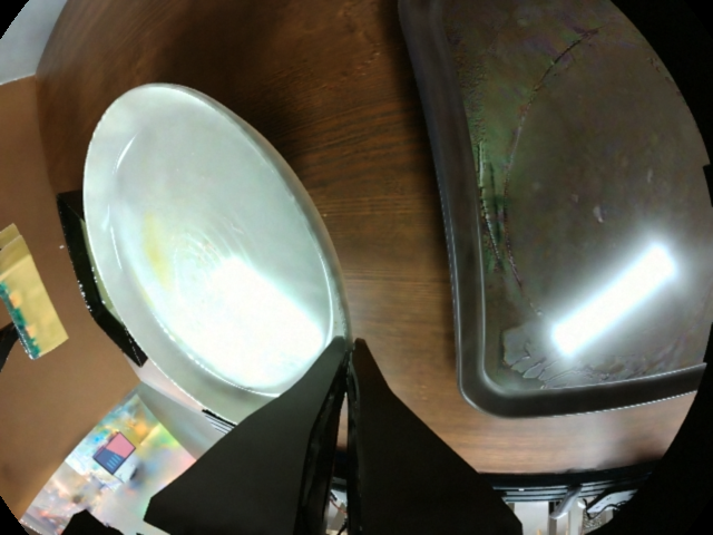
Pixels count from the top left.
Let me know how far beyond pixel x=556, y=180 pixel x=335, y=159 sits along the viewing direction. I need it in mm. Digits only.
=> 40
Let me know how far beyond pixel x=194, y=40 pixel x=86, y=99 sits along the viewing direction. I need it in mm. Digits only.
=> 66
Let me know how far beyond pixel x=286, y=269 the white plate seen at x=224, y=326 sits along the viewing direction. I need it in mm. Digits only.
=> 32
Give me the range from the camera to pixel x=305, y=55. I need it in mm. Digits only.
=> 131
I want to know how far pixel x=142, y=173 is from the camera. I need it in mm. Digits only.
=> 114
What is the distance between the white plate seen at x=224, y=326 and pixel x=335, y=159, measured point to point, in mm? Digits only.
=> 108
